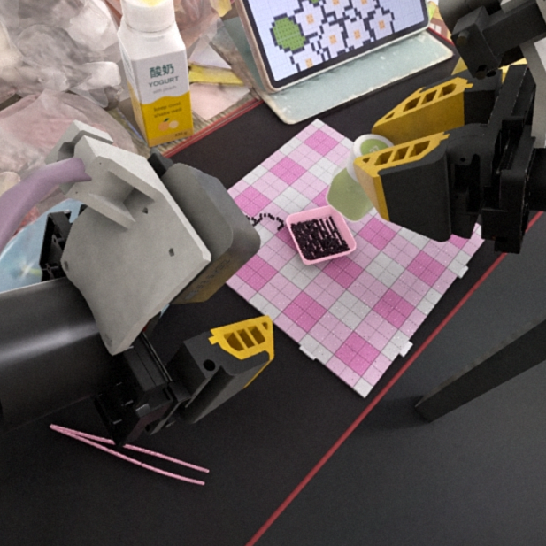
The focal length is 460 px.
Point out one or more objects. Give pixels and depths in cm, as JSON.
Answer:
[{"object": "pink square bead tray", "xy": [326, 212], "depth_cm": 42.3}, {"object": "pink tweezers", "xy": [67, 432], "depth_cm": 31.2}, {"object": "yogurt container", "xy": [158, 74], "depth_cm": 39.9}, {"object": "pink paper scrap", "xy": [211, 102], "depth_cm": 49.9}, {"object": "small jar", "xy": [341, 181], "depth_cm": 30.7}]

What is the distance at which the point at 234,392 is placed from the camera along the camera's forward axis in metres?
0.252

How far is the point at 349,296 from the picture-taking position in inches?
15.31

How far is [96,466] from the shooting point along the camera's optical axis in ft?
1.022

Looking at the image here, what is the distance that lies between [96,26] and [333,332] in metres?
0.336

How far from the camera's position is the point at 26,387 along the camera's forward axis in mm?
177

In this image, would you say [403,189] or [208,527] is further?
[208,527]

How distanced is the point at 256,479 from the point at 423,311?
19.1 centimetres

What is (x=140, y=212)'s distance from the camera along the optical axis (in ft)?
0.562

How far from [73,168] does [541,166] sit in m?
0.206

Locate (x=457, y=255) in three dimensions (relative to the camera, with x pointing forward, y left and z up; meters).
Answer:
(0.420, -0.168, 0.016)

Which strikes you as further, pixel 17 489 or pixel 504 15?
pixel 17 489

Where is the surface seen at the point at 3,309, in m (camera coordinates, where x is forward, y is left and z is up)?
(0.182, 0.106, -0.014)

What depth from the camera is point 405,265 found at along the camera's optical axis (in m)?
0.410

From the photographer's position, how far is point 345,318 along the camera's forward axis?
14.91 inches

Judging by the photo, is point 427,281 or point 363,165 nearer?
point 363,165

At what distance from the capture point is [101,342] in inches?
7.74

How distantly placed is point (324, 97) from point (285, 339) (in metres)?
0.288
